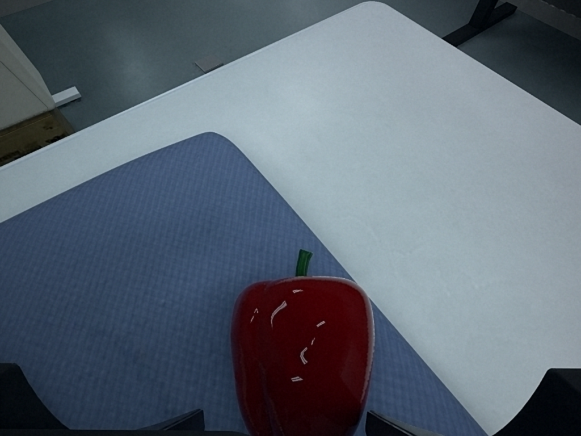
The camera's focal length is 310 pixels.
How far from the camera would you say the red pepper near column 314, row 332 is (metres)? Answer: 0.134m
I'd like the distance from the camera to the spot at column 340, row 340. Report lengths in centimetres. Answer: 13.6cm
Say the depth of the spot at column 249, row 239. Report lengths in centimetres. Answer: 23.5cm
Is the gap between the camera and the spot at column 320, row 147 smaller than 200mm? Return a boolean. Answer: false
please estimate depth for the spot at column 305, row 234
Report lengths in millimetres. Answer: 243mm
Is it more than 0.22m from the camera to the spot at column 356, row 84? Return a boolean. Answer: true
